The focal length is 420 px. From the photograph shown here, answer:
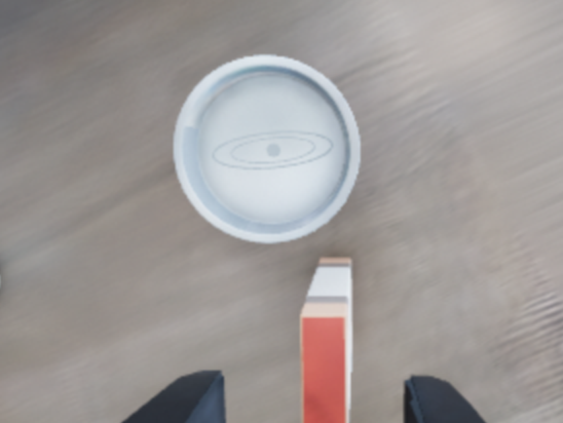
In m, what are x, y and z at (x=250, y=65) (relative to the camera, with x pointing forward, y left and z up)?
(0.141, 0.009, 0.049)

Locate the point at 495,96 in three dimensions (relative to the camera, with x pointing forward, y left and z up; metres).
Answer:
(0.182, -0.104, 0.055)

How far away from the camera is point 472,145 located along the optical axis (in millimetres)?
188

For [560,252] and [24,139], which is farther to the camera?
[24,139]

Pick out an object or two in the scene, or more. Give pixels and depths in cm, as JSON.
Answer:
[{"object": "round can", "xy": [297, 137], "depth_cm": 14.9}]

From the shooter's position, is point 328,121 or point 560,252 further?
point 560,252

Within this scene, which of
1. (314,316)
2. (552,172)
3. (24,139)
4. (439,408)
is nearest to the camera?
(439,408)

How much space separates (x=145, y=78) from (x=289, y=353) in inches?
6.01

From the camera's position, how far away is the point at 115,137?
22.1 centimetres

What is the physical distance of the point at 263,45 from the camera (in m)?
0.200

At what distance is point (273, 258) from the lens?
216mm

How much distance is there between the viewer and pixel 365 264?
20.7 centimetres

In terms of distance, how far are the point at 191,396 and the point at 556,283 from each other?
0.175 metres

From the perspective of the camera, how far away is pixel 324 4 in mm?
192

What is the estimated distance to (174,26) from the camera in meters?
0.207

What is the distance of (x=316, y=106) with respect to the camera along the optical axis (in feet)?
0.479

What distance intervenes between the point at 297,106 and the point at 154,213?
0.351 feet

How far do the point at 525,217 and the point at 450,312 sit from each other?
6.0 centimetres
